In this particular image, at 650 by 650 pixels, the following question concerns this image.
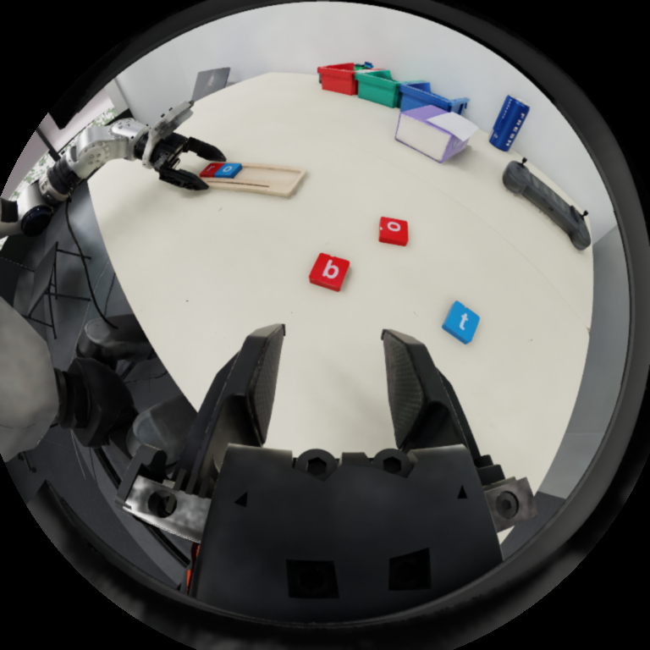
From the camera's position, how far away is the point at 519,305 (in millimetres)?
219

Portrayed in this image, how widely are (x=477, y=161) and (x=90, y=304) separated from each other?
6.953 ft

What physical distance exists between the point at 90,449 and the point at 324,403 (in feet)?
5.543

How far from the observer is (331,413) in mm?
192

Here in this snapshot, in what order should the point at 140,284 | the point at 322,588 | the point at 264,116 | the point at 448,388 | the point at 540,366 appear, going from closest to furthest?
the point at 322,588
the point at 448,388
the point at 540,366
the point at 140,284
the point at 264,116

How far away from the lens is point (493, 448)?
0.566ft

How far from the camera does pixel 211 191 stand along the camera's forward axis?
0.287 metres

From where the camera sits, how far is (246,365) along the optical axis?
6.4 cm

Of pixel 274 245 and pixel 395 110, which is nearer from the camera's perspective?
pixel 274 245

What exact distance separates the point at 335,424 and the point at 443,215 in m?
0.275

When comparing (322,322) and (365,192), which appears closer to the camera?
(322,322)

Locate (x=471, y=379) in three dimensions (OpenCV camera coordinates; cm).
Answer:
(14.0, 5.2, 19.6)

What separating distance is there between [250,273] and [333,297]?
0.297 ft

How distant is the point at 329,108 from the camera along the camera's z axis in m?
0.377

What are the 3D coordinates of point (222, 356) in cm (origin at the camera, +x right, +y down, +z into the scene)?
(-9.6, 3.0, 20.9)

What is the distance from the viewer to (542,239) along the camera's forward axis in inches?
10.03

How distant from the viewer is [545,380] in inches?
7.46
